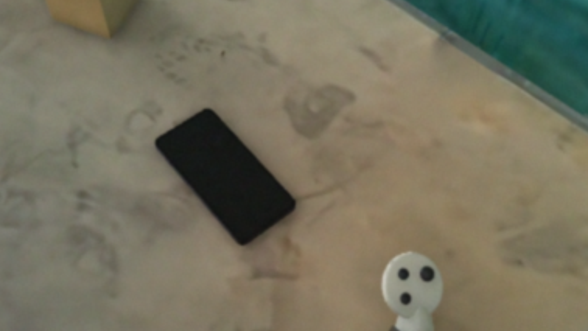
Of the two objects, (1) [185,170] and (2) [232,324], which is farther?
(1) [185,170]

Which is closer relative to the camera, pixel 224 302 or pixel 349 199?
pixel 224 302

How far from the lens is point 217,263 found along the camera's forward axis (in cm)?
73.6

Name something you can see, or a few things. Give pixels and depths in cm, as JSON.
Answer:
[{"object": "black phone", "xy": [206, 148], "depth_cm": 79.6}]

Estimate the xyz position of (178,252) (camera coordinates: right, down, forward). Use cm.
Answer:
(-12.0, 9.1, 74.1)

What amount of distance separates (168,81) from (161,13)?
108 millimetres

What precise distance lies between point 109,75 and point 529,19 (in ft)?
1.766

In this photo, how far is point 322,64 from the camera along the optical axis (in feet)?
2.875

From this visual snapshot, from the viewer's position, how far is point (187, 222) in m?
0.759

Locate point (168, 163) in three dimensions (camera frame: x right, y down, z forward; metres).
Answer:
(-0.139, -0.001, 0.795)

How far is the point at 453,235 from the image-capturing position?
30.00 inches

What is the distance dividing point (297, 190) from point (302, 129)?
8.1cm

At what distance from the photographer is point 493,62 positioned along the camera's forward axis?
0.888 metres

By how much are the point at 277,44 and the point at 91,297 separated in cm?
38.0

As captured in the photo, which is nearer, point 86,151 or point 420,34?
point 86,151

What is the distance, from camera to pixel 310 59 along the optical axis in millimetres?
879

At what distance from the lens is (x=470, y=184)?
0.796m

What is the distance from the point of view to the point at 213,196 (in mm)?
765
